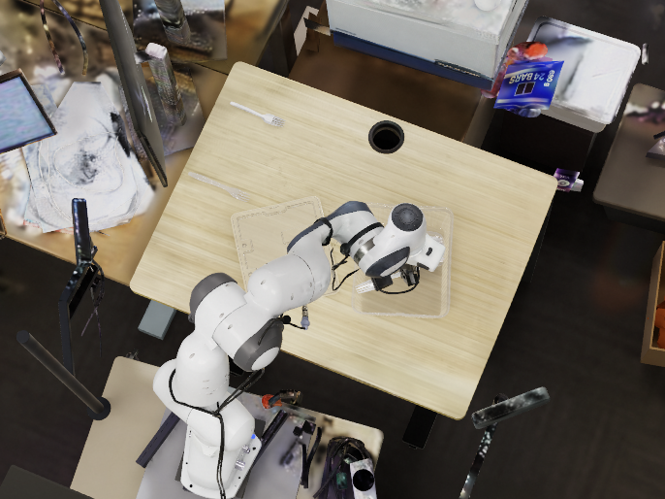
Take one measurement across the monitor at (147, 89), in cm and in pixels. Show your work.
True span: about 20.4 cm
Endpoints: (120, 97), (191, 77)
Apparent span = sqrt((191 - 120)^2 + (97 - 77)^2) = 74 px
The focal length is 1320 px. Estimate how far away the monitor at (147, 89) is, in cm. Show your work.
Depth = focal length * true span / apparent span = 1320 * 20.4 / 74 = 363.9 cm
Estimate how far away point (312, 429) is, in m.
3.252
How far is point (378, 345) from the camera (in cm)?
324.6
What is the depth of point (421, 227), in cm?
284.2
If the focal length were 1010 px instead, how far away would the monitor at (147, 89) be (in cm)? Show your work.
Depth = focal length * true span / apparent span = 1010 * 20.4 / 74 = 278.4 cm
